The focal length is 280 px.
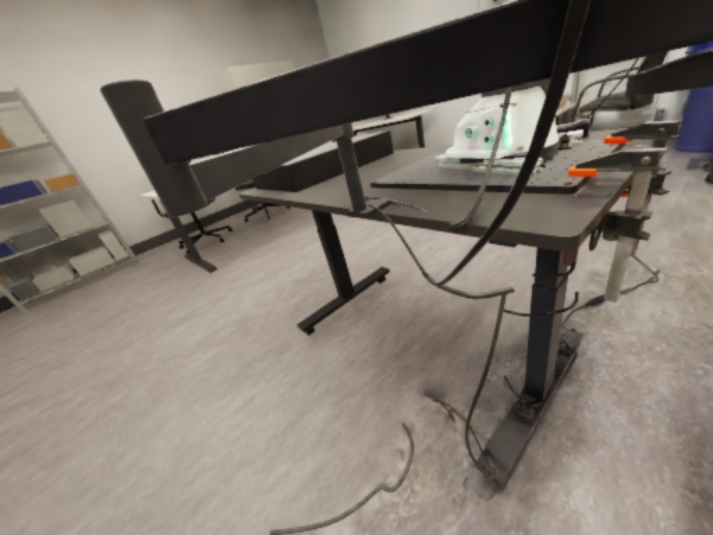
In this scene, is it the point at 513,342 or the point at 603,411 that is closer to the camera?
the point at 603,411

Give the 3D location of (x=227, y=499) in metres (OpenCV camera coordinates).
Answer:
(-0.397, 0.715, 0.866)

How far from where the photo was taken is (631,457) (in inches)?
28.60

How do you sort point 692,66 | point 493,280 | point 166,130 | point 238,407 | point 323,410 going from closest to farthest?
point 692,66 → point 166,130 → point 323,410 → point 238,407 → point 493,280

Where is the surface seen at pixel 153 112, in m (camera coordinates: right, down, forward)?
(-0.108, -0.083, 0.150)

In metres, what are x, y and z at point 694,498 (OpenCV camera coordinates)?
(0.769, 0.525, 0.639)

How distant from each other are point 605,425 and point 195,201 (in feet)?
3.729

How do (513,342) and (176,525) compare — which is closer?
(176,525)

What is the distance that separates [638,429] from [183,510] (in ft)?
4.437

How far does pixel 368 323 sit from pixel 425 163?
86.6 cm

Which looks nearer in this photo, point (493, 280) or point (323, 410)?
point (323, 410)

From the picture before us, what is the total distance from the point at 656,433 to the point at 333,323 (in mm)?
1193

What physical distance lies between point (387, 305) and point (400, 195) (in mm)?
963

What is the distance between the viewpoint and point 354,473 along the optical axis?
84.7 centimetres

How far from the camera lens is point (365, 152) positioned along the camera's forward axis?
3.492 feet

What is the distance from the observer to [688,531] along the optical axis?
599 mm

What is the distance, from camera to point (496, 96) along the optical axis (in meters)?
0.532

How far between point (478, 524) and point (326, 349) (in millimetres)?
822

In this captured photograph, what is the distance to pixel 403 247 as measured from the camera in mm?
2075

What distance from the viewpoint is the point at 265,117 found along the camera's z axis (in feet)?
0.426

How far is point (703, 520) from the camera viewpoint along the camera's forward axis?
1.992 ft

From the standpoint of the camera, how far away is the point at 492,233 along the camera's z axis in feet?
0.478

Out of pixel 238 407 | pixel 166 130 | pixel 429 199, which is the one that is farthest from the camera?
pixel 238 407
